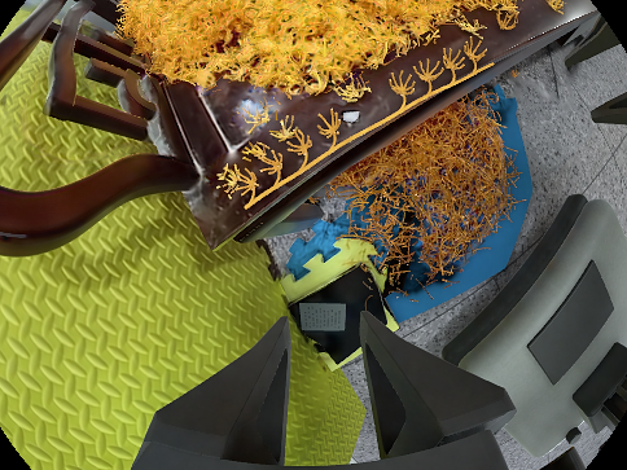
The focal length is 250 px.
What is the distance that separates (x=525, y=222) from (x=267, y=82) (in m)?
0.605

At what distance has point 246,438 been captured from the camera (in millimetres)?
42

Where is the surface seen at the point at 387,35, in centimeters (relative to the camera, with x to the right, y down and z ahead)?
(7.4, -19.5, 18.5)

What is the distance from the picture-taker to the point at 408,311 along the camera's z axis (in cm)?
52.2

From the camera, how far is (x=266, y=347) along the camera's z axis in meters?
0.075

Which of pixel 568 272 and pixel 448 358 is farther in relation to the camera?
pixel 448 358

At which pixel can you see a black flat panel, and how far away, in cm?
(338, 337), 51.6 cm

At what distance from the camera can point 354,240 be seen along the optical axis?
0.516 metres

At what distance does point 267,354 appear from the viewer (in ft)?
0.231

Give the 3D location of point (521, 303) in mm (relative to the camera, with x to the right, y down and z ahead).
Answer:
(375, 125, 333)

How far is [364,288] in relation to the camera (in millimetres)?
496

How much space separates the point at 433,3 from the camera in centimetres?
16.1

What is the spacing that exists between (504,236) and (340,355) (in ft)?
1.509

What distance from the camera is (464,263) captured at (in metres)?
0.474

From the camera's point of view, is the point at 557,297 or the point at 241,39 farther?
the point at 557,297

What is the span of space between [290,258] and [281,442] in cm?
52.2

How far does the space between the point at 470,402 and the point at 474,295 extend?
0.578 meters
